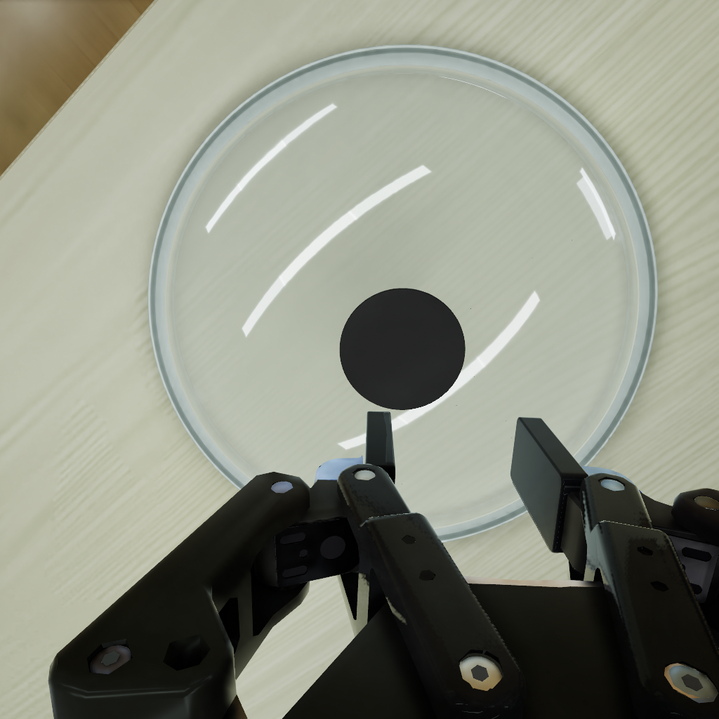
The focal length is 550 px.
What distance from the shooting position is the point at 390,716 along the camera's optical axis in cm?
6.8

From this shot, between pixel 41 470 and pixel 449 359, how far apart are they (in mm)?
272

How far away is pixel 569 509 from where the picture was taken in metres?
0.128

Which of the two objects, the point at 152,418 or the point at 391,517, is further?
the point at 152,418

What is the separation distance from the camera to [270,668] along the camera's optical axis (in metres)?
0.387

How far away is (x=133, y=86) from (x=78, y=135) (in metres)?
0.040

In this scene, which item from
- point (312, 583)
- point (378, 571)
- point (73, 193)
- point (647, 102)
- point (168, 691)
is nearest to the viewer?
point (168, 691)

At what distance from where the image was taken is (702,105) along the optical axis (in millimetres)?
280

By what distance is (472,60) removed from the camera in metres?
0.266

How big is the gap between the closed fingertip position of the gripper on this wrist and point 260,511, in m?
0.078

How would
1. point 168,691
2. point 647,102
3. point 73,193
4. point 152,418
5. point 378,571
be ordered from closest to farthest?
1. point 168,691
2. point 378,571
3. point 647,102
4. point 73,193
5. point 152,418

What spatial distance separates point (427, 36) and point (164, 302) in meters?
0.195

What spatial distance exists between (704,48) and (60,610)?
1.675 ft

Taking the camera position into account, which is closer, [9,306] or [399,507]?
[399,507]

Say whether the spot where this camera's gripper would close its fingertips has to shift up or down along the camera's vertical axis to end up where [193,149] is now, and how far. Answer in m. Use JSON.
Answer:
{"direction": "up", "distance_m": 0.137}

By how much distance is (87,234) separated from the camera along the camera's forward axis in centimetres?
30.7

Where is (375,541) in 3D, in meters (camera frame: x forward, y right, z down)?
(0.092, 0.003, 0.031)

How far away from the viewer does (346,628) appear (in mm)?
375

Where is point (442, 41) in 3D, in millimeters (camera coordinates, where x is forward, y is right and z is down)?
(275, 42, -159)

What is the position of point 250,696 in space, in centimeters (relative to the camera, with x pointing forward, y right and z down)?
(39.4, -7.8, 24.1)

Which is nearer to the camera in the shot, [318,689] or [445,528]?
[318,689]

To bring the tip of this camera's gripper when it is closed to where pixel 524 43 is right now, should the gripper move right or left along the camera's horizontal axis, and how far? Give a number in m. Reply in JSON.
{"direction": "right", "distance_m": 0.055}

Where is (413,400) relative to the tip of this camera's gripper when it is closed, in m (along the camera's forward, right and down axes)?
(0.090, -0.002, -0.006)

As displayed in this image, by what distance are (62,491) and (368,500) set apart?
31.5cm

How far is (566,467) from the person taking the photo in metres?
0.132

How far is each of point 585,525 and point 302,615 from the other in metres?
0.311

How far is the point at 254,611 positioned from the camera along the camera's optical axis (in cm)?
11.1
